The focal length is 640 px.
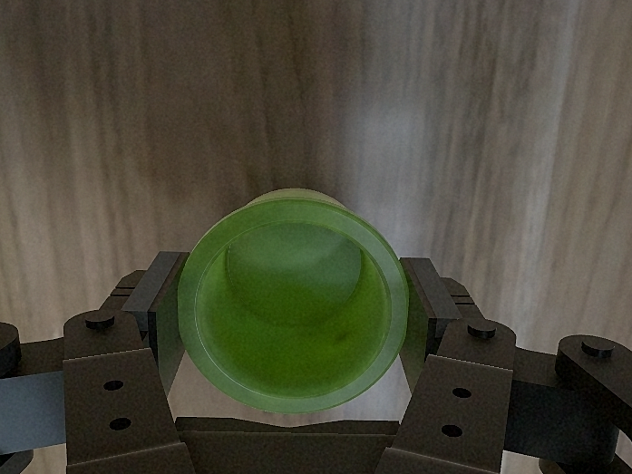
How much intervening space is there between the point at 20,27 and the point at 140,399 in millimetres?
132

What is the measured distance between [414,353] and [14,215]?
4.94 inches

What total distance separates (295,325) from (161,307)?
59 mm

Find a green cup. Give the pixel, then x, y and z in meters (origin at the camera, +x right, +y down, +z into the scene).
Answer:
[272, 335], at (-0.012, 0.026, 0.170)

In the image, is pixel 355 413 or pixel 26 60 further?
pixel 355 413

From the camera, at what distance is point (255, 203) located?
0.135 m

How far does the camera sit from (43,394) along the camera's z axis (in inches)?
4.14

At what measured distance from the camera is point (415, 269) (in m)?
0.144

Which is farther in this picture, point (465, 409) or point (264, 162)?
point (264, 162)

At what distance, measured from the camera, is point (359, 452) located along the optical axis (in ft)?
0.265

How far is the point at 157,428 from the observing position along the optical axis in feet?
0.244

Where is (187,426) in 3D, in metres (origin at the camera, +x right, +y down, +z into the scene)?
(-0.017, 0.026, 0.087)

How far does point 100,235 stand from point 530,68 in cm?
13.2

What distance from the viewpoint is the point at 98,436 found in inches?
2.86

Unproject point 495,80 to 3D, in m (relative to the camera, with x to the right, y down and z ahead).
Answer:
(0.050, -0.043, 0.177)

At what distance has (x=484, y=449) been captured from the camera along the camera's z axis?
73 mm

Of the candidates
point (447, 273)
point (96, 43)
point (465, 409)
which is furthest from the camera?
point (447, 273)

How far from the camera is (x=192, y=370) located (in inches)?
8.03
